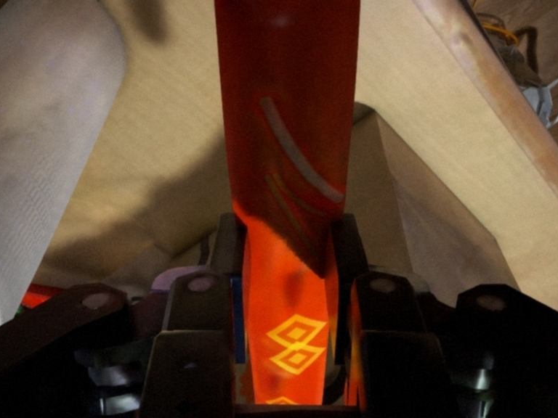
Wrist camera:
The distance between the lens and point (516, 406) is 11.1 centimeters.
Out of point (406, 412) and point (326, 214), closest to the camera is point (406, 412).
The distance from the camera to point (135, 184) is 59.4 centimeters.
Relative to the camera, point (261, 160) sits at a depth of 12.4 centimeters.
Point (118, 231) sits 63.9 centimeters from the camera.
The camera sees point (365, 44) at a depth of 48.8 centimeters.
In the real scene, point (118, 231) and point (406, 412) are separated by 59.8 centimeters, point to point.
